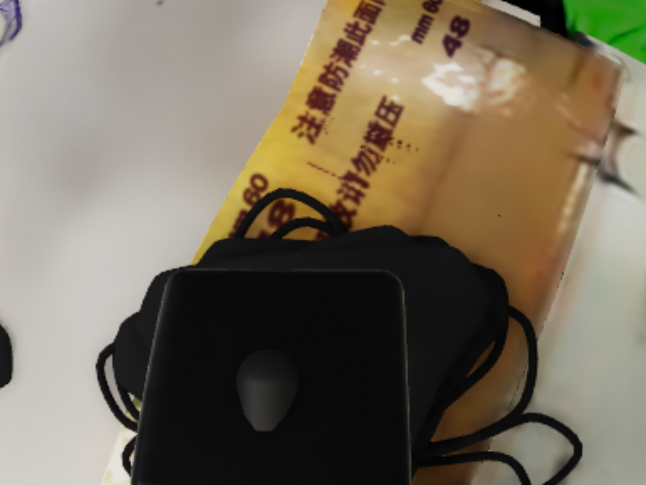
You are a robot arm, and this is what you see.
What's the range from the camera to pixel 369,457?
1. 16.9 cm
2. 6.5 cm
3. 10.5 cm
2.
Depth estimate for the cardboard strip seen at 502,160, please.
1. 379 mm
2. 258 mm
2.
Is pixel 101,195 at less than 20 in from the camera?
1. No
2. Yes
2.
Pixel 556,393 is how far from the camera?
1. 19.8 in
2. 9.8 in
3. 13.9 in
2.
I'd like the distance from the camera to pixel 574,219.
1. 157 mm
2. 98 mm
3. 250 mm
3.
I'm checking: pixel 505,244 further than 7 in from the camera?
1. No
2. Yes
2.
